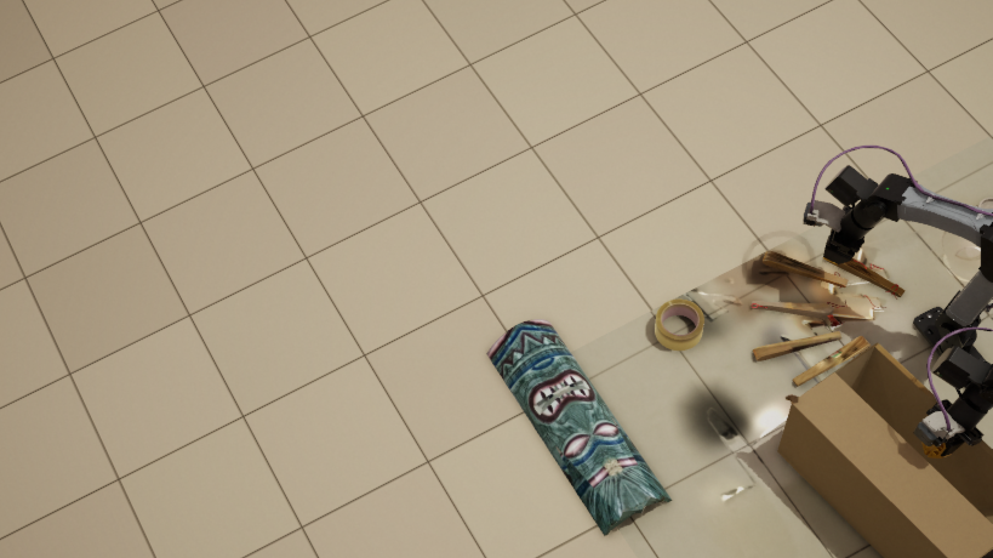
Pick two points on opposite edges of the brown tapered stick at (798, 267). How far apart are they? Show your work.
Real span ≈ 18.7 cm
Endpoints: (763, 256), (847, 283)
Span in pixels = √((847 - 763)² + (283 - 256)²) = 88 px
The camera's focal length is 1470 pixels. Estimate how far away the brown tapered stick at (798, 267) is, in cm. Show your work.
Depth = focal length · real span / span in pixels = 1470 · 18.7 / 88 = 312.4 cm
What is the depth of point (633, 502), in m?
2.978
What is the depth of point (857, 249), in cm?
302.5
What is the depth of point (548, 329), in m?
3.235
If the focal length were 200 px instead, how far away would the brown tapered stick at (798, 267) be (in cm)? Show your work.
Depth = focal length · real span / span in pixels = 200 · 18.7 / 88 = 42.5 cm
